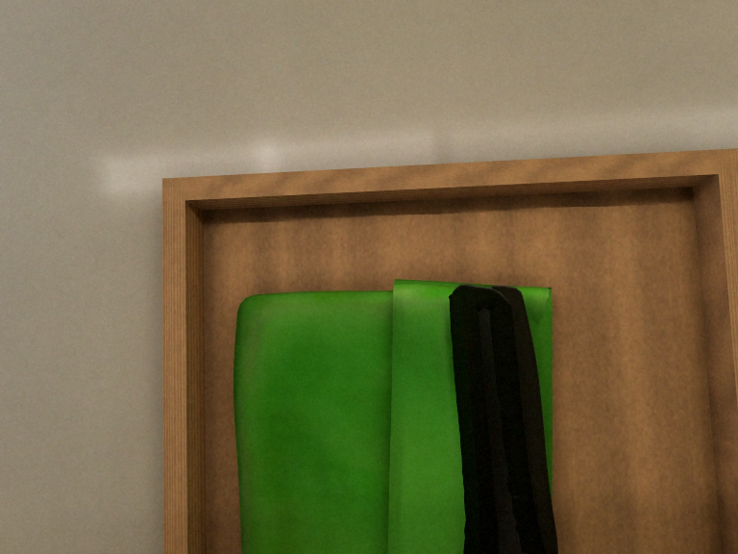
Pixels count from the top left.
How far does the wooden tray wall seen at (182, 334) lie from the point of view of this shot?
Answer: approximately 192 mm
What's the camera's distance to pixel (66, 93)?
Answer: approximately 228 mm
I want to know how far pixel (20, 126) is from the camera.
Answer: approximately 229 mm
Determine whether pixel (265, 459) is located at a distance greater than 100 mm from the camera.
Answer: yes
